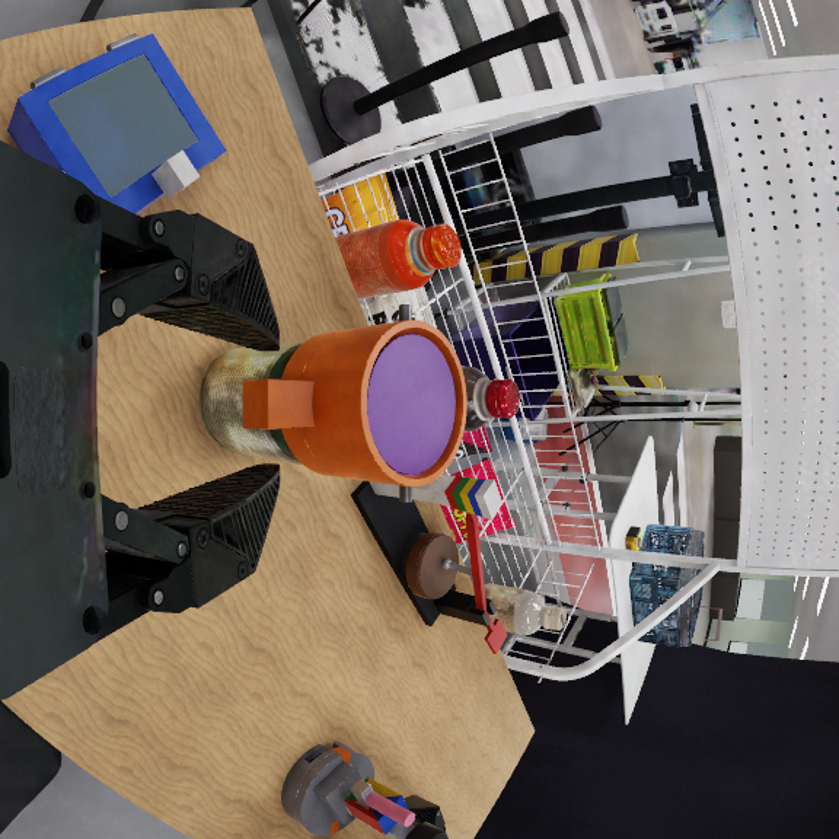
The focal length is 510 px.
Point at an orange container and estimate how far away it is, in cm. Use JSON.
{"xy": [335, 399], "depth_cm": 20.3}
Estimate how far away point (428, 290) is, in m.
1.98
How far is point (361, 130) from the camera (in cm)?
160.6
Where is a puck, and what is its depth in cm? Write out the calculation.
Position in the image: (420, 564)
Edges: (424, 598), (440, 533)
Span in the image = sqrt((440 - 424)**2 + (598 - 533)**2) = 67 px
Real span ~ 6.0 cm
Distance from the camera = focal length * real span / span in the image = 510 * 6.0 / 67 = 45.7 cm
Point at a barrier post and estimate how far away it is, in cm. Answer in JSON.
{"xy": [587, 114], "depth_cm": 121.7}
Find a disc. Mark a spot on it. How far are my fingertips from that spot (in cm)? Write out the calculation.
Where the fingertips would meet: pixel (275, 409), depth ~ 20.0 cm
Disc: pixel (428, 402), depth ~ 23.3 cm
Forward = object depth - fingertip depth = 23.3 - 20.0 = 3.3 cm
Right of the fingertips ~ 6.2 cm
Down from the fingertips ~ -0.4 cm
Total distance = sqrt(forward**2 + right**2 + down**2) = sqrt(3.3**2 + 6.2**2 + (-0.4)**2) = 7.0 cm
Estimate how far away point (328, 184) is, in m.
0.67
